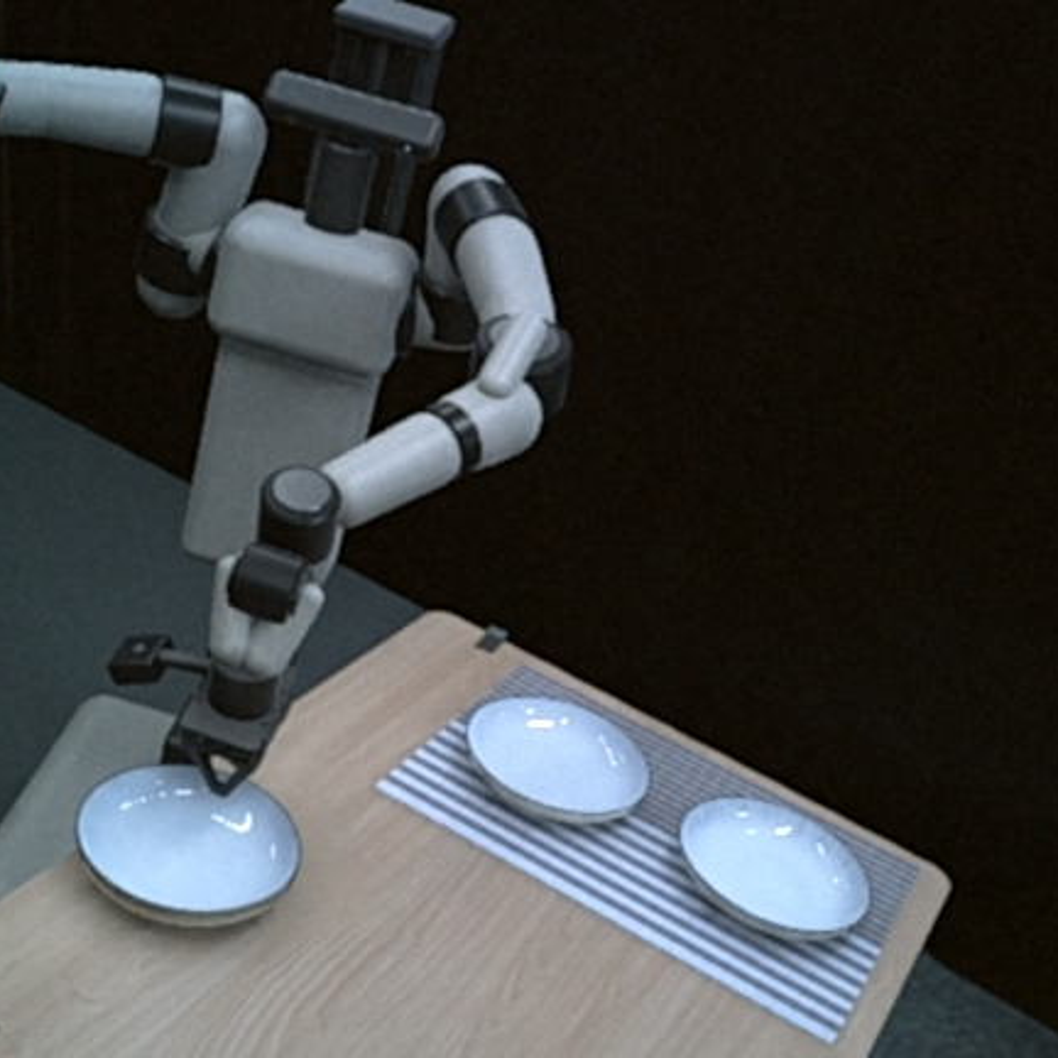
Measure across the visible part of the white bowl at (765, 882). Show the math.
Real span ≈ 18.0 cm
Edge pixels: (681, 823), (866, 915)
Span in pixels = √((866 - 681)² + (915 - 823)²) = 207 px
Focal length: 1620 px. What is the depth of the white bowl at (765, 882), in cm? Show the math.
Depth = focal length · real span / span in pixels = 1620 · 18.0 / 207 = 140.9 cm
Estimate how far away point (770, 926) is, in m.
1.38
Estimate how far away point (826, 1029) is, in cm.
132.6
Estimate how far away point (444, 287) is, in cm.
165.7
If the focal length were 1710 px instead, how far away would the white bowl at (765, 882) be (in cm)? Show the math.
Depth = focal length · real span / span in pixels = 1710 · 18.0 / 207 = 148.7 cm
